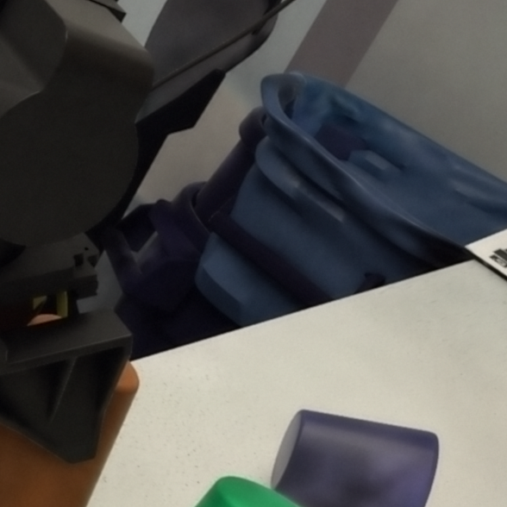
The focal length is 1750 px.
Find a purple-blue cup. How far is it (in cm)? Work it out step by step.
Location: (382, 489)
Opposite edges: (278, 450), (427, 499)
Size in pixels = √((427 − 278)² + (499 − 450)²) = 157 px
Real size ≈ 9.4 cm
Depth = focal length × real size ÷ size in pixels = 1750 × 9.4 ÷ 157 = 104.8 cm
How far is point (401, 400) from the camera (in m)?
1.311
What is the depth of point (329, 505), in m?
1.010
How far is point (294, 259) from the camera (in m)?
2.160
